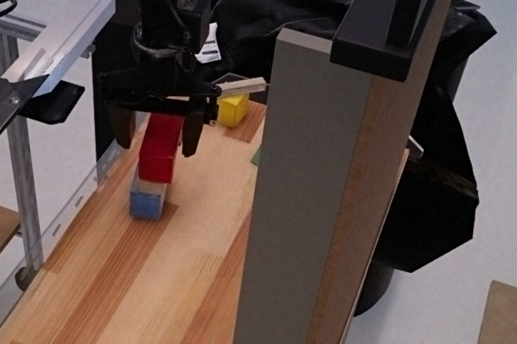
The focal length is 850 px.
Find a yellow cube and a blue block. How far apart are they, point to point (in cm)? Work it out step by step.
Yellow cube: at (235, 109), depth ≈ 82.4 cm
Blue block: at (142, 201), depth ≈ 73.5 cm
Difference across the image ≈ 12.5 cm
Depth difference = 82.4 − 73.5 = 8.9 cm
Distance = √(difference across the image² + depth difference²) = √(12.5² + 8.9²) = 15.3 cm
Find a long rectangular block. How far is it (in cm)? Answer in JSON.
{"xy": [260, 86], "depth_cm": 84.2}
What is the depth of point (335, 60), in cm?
32.8
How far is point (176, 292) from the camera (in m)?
0.696
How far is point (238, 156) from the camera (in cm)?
81.5
